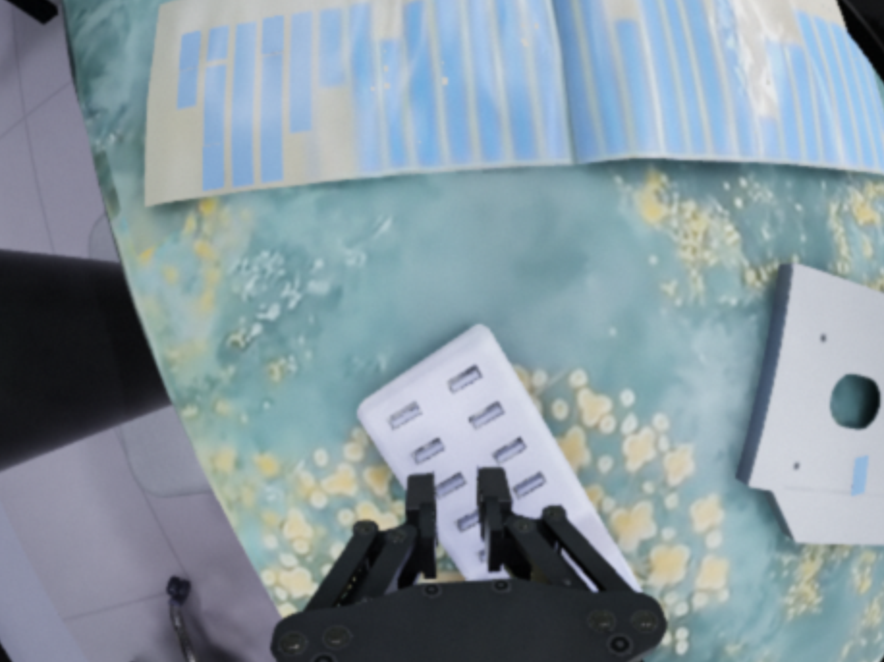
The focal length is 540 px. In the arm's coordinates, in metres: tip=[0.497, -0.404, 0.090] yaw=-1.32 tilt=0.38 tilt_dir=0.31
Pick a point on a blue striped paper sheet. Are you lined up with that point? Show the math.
Blue striped paper sheet: pixel (506, 66)
Where the gripper would land: (454, 461)
Gap right in the image ≈ 0.032 m
Gap up in the image ≈ 0.157 m
Image right, in the arm's axes = (cos(yaw), sin(yaw)) = (cos(-1.32), sin(-1.32)) = (0.248, -0.969)
Image up, in the arm's axes = (-sin(yaw), cos(yaw)) = (0.969, 0.248)
Move = gap right × image right + gap up × image up = 0.032 × (0.248, -0.969) + 0.157 × (0.969, 0.248) = (0.160, 0.008) m
Goal = tip + move = (0.497, -0.404) + (0.160, 0.008) = (0.657, -0.396) m
Distance to move = √(0.160² + 0.008²) = 0.160 m
Lined up (within 0.02 m)? 0.160 ≥ 0.02, so no
